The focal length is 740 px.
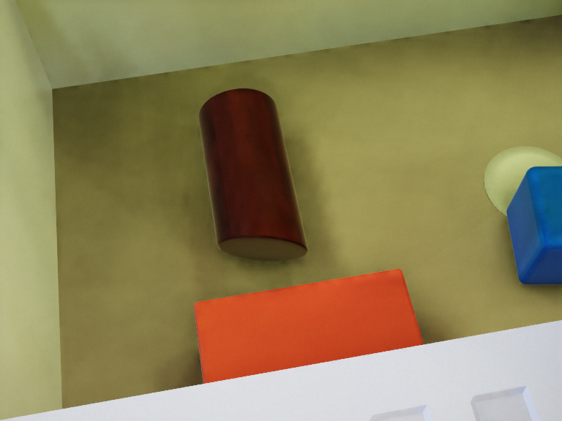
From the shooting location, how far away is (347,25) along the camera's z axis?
0.289 m

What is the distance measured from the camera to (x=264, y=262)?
0.248 meters

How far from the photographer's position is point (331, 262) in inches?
9.75

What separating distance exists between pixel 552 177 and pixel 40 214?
16.1cm

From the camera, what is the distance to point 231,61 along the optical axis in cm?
29.3

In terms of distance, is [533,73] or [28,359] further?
[533,73]

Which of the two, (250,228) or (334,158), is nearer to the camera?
(250,228)

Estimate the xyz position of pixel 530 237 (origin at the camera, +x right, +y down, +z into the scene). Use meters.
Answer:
(0.077, 0.008, 0.229)

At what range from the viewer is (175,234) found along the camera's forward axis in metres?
0.254

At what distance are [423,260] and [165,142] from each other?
10.3 cm

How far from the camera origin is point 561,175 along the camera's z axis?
230mm

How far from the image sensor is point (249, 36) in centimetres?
28.4

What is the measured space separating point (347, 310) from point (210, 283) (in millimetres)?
57

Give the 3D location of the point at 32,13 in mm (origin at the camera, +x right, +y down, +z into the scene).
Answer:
(-86, -68, 256)

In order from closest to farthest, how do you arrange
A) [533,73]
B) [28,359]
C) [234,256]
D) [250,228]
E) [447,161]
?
1. [28,359]
2. [250,228]
3. [234,256]
4. [447,161]
5. [533,73]

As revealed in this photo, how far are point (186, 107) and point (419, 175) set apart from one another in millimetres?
91

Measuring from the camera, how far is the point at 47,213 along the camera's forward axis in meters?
0.245
